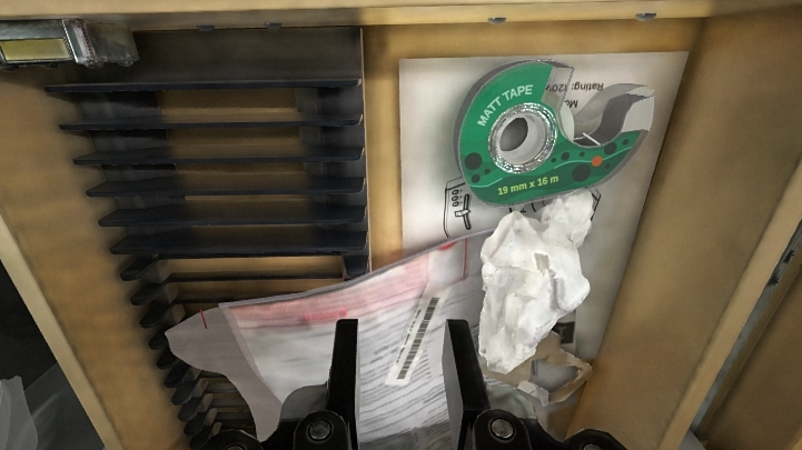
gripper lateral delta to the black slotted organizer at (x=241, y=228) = Left: 3.8 inches.
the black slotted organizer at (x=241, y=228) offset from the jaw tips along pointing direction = 4.8 inches.
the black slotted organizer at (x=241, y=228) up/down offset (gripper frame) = Down: 0.6 inches.
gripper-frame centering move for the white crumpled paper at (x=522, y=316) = Right: 2.9 inches, then down: 2.0 inches.
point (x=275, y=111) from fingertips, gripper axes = Left: 2.6 inches, then up: 2.0 inches, then forward: 5.2 inches.
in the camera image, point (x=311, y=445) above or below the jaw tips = Below.
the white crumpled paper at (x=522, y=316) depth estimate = 8.8 inches.
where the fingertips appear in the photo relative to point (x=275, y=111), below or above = Below.
